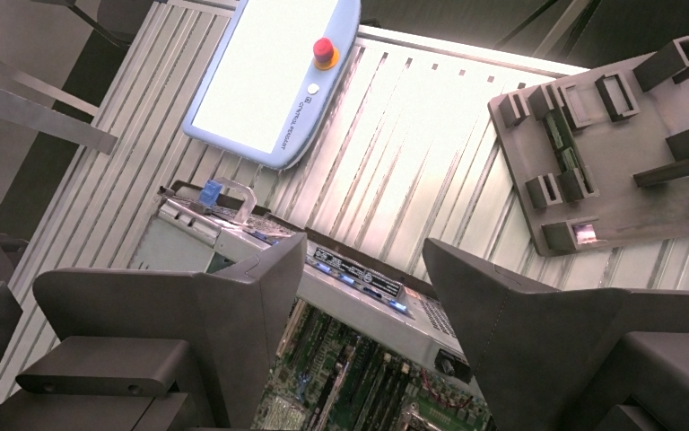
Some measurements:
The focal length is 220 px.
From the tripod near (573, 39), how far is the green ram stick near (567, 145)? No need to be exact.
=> 86 cm.
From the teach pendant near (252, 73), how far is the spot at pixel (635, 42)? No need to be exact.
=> 176 cm.
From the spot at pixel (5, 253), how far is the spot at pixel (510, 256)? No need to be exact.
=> 186 cm.
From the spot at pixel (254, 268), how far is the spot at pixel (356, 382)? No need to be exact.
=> 27 cm.
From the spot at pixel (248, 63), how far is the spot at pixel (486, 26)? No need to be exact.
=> 146 cm.
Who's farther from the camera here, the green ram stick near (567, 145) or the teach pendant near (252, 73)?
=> The teach pendant.
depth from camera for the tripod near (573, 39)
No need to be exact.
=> 73 cm.
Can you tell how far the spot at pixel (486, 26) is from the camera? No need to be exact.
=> 117 cm.
